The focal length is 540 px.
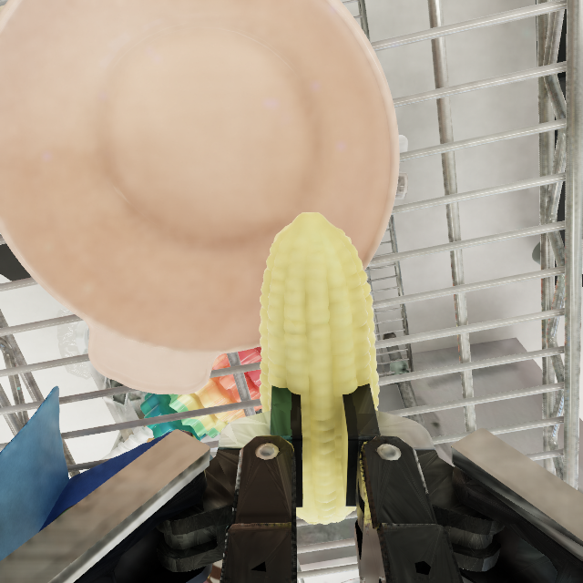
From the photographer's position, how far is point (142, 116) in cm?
19.1

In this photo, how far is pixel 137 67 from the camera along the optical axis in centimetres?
18.4

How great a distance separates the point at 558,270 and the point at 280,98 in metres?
0.134

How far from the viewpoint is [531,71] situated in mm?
192

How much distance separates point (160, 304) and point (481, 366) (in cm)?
14.5

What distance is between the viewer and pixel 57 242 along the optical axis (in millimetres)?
180

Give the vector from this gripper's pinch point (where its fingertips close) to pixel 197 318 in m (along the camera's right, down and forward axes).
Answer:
(-0.041, -0.017, 0.035)

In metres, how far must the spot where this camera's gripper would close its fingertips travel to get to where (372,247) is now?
0.043

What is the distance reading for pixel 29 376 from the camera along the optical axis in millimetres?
277

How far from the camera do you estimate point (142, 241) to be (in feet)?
0.673

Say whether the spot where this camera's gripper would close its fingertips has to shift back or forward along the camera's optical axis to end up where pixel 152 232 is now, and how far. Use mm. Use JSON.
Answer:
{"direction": "forward", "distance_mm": 50}

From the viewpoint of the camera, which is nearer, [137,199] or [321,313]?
[321,313]

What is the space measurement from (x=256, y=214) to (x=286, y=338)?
87 mm

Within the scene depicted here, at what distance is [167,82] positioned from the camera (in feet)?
0.611

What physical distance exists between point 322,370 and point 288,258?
2.9 cm

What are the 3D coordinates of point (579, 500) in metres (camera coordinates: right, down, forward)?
(0.051, 0.037, 0.095)

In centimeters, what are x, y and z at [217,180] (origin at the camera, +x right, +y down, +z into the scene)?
(-2.8, -4.1, 20.1)

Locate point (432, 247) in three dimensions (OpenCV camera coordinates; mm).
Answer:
(58, -18, 220)

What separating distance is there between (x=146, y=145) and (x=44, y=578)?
15.0 centimetres

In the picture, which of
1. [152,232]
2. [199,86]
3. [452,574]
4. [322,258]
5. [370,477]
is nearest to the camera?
[452,574]

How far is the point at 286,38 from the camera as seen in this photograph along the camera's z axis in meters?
0.176

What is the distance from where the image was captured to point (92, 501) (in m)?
0.095

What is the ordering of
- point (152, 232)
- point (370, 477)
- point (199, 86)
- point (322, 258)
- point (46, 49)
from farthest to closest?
point (152, 232)
point (199, 86)
point (46, 49)
point (322, 258)
point (370, 477)

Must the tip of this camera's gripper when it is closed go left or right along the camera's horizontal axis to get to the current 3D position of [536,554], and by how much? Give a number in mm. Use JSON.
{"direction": "right", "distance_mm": 40}

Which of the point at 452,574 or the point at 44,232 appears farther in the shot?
the point at 44,232

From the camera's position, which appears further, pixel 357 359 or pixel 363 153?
pixel 363 153

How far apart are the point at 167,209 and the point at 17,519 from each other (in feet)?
0.463
